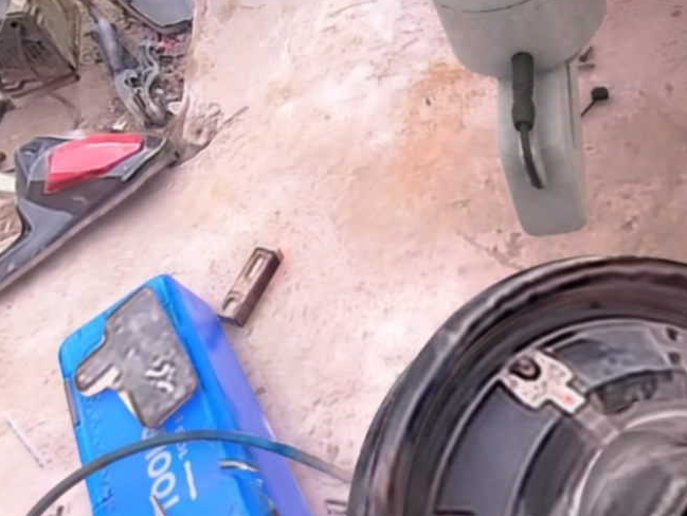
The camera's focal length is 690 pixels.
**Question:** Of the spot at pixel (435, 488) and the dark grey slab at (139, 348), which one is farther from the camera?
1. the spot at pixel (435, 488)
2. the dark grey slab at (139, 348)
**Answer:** 2

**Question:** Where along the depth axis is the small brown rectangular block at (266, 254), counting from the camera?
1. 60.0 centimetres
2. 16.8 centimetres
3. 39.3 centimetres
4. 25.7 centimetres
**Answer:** 1

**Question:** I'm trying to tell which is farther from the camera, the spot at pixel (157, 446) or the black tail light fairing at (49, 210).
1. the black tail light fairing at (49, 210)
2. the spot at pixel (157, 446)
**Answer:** 1

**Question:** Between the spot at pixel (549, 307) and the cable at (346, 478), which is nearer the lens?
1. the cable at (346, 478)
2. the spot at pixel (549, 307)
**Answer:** 2

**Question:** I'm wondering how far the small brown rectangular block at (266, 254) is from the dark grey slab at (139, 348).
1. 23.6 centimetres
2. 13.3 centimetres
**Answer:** 2

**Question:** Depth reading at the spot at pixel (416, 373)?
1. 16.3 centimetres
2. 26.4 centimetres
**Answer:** 2

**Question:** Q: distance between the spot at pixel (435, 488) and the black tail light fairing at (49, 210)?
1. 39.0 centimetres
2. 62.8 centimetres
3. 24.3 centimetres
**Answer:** 2

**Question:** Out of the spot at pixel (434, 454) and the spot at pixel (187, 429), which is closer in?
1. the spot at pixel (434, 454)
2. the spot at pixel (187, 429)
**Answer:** 1

